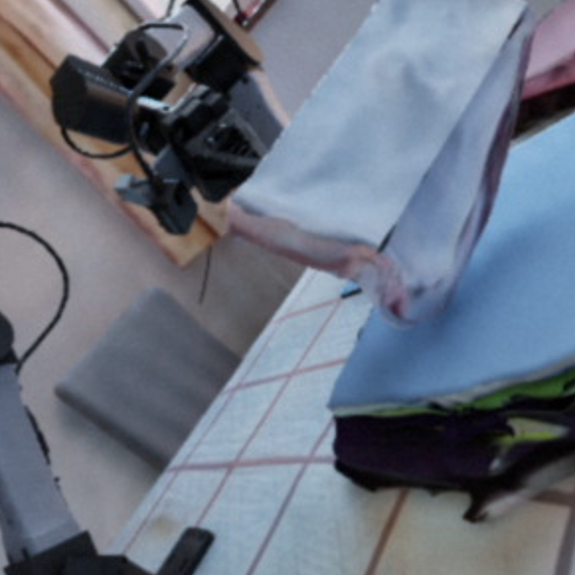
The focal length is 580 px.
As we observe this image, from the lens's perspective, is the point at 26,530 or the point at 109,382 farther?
the point at 109,382

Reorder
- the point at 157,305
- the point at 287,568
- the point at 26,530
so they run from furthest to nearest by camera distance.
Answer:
the point at 157,305 > the point at 26,530 > the point at 287,568

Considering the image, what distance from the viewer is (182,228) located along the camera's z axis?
60.3 centimetres

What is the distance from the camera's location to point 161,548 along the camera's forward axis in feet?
2.513

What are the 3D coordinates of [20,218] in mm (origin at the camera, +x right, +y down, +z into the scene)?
(-829, -209, 2011)

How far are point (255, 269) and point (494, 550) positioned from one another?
81.97 inches

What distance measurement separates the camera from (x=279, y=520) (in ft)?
2.002

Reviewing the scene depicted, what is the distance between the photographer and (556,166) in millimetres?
513

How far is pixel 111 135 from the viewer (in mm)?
634

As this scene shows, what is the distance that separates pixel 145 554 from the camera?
78.7 cm

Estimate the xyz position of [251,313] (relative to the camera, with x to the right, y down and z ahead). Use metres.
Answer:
(-0.134, 0.106, 2.368)

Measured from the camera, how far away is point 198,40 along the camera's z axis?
84.4cm

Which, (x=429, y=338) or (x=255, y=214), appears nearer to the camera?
(x=255, y=214)

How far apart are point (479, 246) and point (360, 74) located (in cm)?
17.7

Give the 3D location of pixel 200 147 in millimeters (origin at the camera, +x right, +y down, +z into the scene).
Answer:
(-80, -133, 593)

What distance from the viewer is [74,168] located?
7.037 ft

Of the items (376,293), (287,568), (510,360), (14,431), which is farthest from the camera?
(14,431)

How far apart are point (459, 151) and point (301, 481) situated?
1.282ft

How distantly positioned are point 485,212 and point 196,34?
0.542 meters

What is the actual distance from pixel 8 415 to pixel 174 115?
35.1 centimetres

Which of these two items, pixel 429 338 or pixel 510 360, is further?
pixel 429 338

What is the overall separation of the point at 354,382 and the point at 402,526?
128mm

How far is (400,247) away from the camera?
390mm
